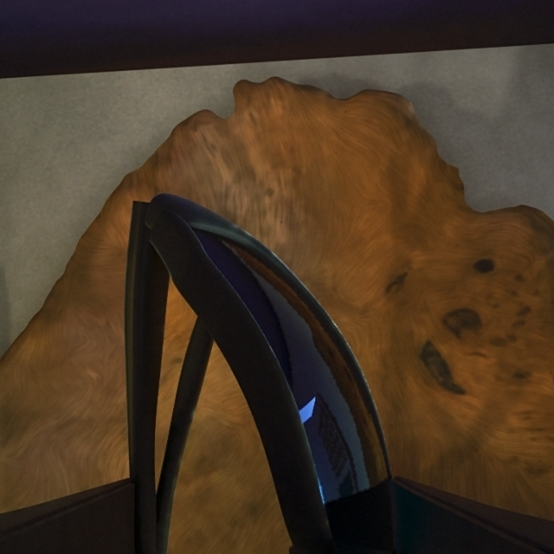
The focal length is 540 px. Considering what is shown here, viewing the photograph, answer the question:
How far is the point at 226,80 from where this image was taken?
0.262 meters

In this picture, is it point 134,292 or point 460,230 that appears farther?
point 460,230

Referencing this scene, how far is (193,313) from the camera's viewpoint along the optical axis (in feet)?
0.726

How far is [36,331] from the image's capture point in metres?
0.226

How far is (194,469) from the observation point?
0.798ft

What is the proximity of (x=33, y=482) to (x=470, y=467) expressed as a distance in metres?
0.183

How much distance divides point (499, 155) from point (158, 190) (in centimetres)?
15.7

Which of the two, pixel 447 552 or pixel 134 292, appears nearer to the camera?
pixel 447 552

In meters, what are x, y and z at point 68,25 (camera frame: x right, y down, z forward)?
(-0.105, -0.127, 0.273)

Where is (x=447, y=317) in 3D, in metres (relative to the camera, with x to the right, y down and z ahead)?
(0.068, 0.016, 0.214)

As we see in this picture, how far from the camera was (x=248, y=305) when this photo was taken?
0.079m

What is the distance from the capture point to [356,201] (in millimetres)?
223

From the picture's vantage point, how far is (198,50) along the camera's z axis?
1.009 ft

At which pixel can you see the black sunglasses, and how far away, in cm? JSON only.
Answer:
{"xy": [234, 304], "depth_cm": 7.6}

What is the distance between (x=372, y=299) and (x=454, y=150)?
3.32 inches

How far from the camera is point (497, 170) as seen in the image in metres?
0.251

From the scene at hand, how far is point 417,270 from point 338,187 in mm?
47

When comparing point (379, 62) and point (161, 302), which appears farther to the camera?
point (379, 62)
